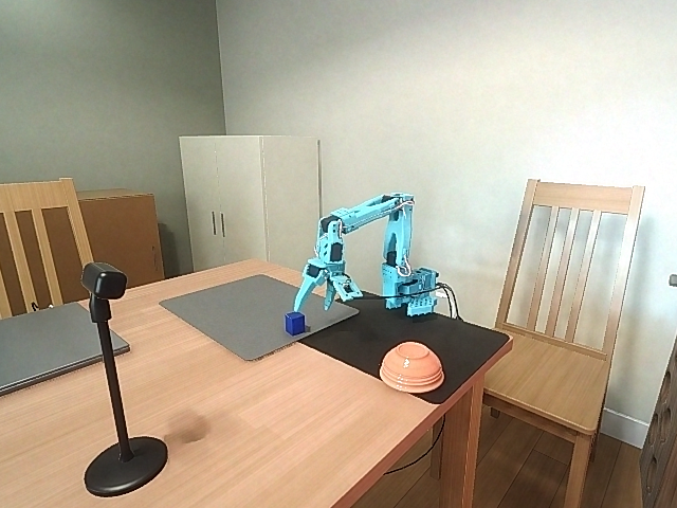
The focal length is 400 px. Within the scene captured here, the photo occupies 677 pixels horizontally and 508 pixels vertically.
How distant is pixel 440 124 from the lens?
1782mm

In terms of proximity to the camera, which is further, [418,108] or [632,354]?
[418,108]

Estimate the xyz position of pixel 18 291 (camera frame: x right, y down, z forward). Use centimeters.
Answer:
(-143.9, 17.0, 189.8)

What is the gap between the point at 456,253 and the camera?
1853 mm

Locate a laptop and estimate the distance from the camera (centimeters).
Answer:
(37, 338), 76.8 centimeters

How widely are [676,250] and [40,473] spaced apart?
169.5cm

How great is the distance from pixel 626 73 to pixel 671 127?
230 millimetres

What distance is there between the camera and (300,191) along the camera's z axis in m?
2.279

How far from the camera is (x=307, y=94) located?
7.647ft

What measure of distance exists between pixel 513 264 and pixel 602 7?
2.990 feet

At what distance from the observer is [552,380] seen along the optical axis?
1149mm

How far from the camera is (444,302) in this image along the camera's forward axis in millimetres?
1952

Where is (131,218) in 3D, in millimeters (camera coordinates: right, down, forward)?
(-1087, -187, 2181)

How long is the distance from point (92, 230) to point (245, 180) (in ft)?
2.565

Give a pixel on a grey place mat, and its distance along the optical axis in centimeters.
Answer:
(251, 300), 96.6 centimeters

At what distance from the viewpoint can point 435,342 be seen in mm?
747

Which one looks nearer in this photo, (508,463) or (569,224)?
(569,224)

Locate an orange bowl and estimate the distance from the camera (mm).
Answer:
[400, 369], 606 mm

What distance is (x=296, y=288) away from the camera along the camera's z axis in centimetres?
103.8

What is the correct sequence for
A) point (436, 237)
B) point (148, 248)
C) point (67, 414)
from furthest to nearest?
1. point (148, 248)
2. point (436, 237)
3. point (67, 414)
